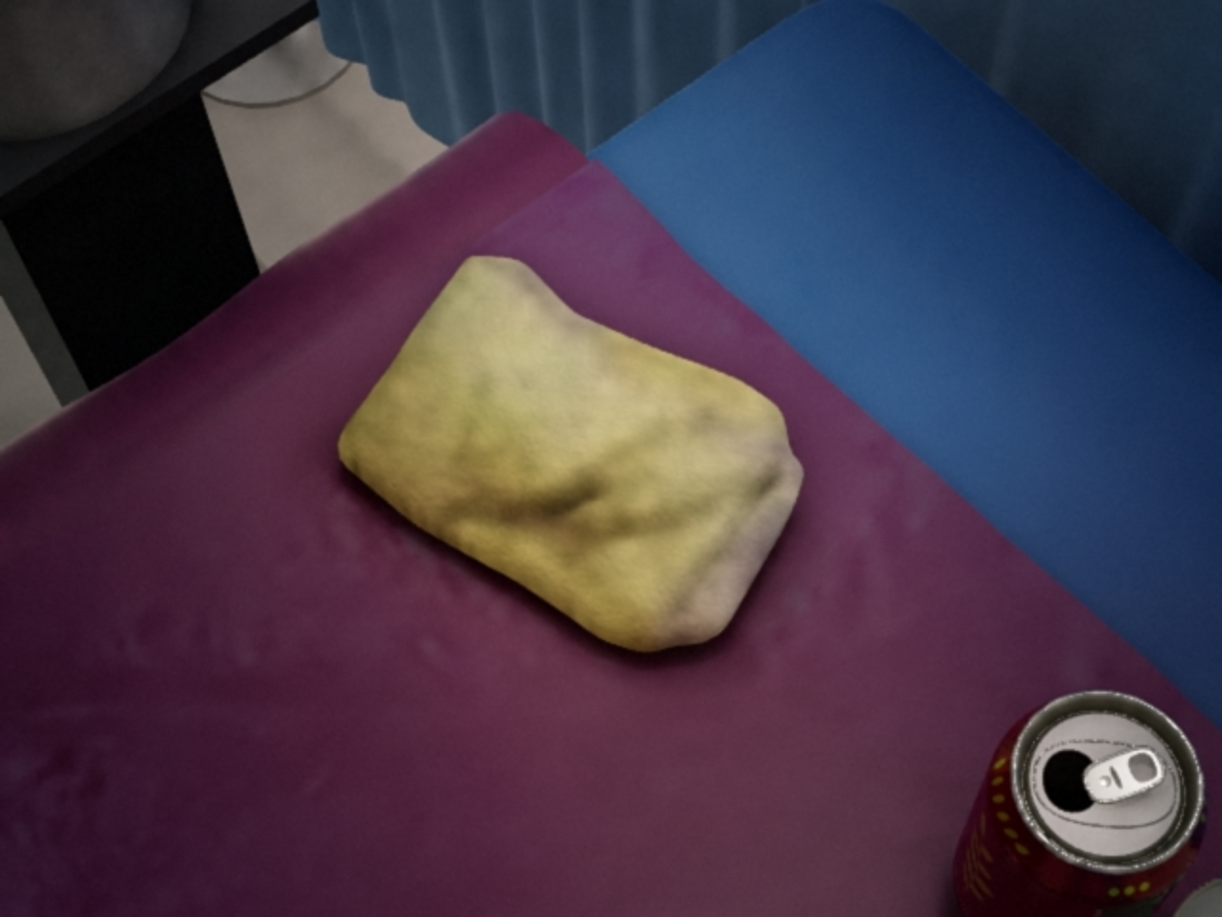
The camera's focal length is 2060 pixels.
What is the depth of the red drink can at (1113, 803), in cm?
62.2
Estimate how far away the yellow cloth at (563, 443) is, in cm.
77.2
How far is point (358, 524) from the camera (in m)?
0.77
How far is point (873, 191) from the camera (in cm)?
83.7
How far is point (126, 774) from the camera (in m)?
0.73
